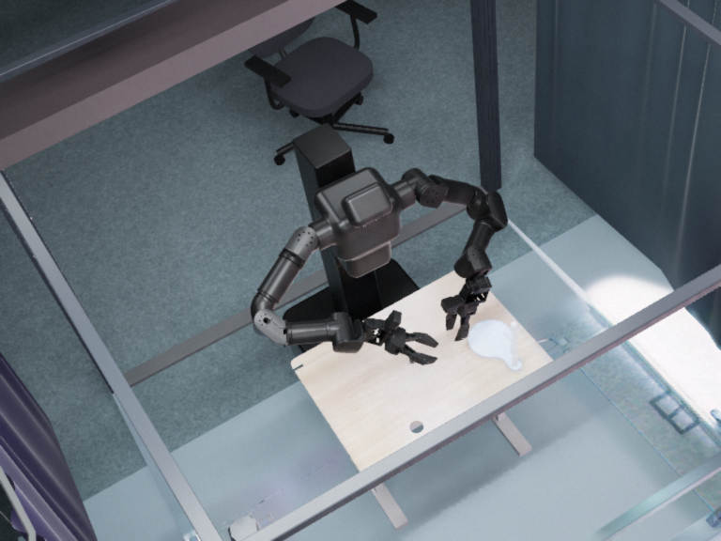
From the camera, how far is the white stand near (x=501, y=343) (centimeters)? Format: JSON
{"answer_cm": 375}
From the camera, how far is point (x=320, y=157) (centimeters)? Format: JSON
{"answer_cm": 348}
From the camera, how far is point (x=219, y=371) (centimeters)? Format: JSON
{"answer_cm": 461}
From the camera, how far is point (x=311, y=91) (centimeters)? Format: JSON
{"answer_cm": 499}
